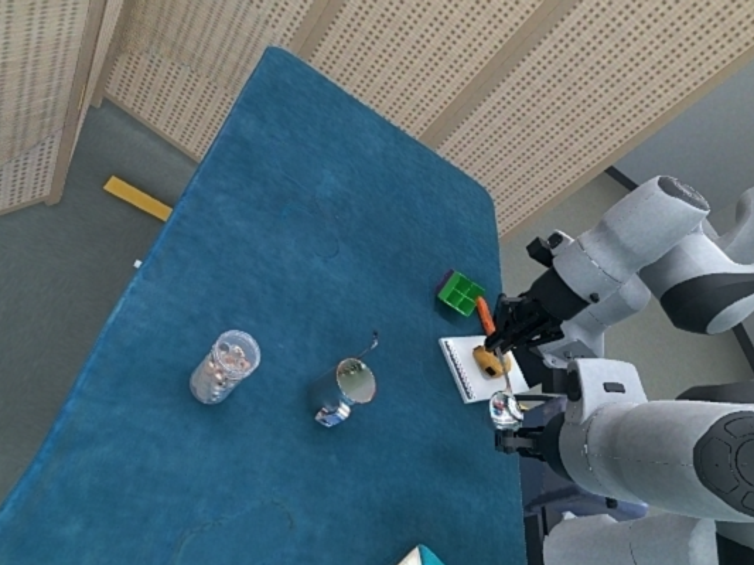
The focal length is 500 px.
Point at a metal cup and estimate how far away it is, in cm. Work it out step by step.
Location: (328, 408)
Edges: (338, 365), (367, 400)
Size in the image = √((367 - 338)² + (400 - 365)²) = 45 px
Real size ≈ 6.5 cm
Depth = focal length × real size / size in the image = 500 × 6.5 / 45 = 72.2 cm
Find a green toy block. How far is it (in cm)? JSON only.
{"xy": [467, 296], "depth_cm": 100.1}
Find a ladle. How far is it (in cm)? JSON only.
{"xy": [498, 409], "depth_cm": 76.0}
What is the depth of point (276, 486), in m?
0.629
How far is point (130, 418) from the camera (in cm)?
57.8
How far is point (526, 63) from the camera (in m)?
1.440
